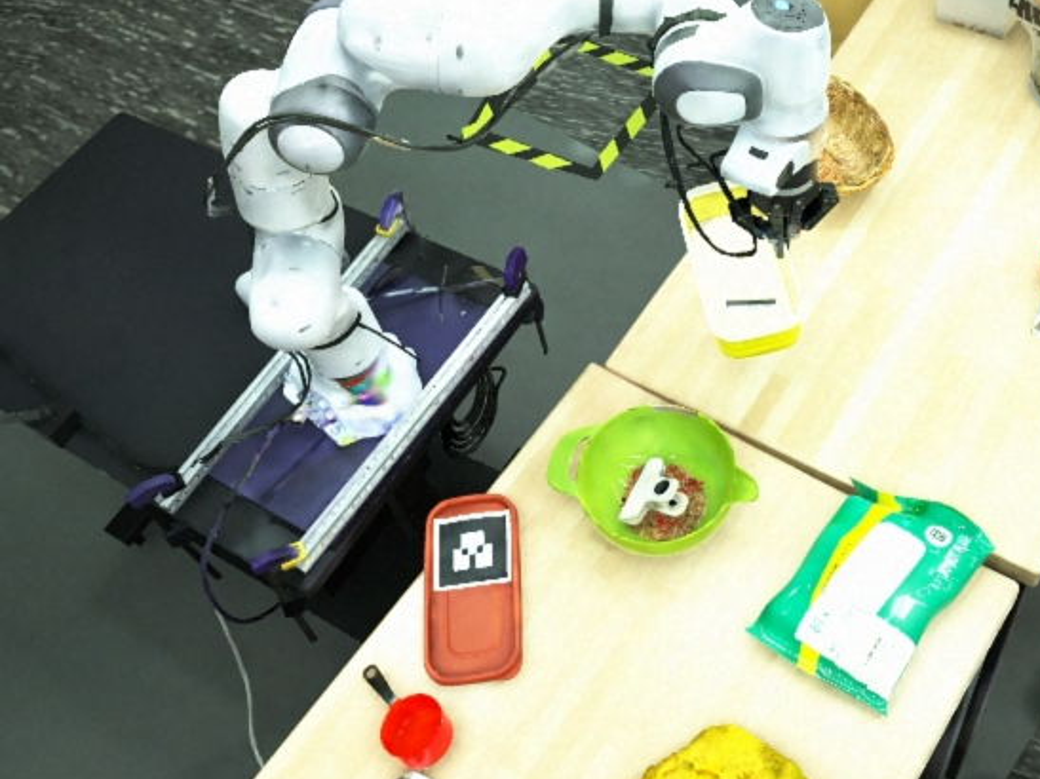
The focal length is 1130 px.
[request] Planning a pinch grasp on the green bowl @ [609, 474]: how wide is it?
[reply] 0.19 m
